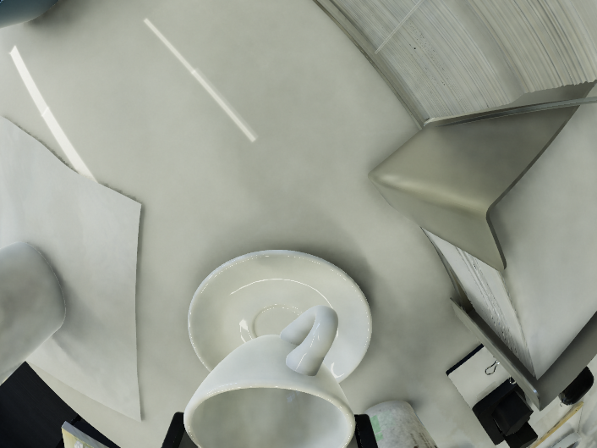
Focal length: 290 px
[INFO] axial distance tip to the black holder at x=502, y=424 (cm): 4.4
[INFO] alignment offset from the gripper's centerline to the black holder at x=502, y=424 (cm; positive means right and up): +22.9, -13.6
[INFO] the white board at x=468, y=385 along-axis offset from the jaw tips (cm): 8.1
[INFO] lateral correction for the white board at x=468, y=385: right
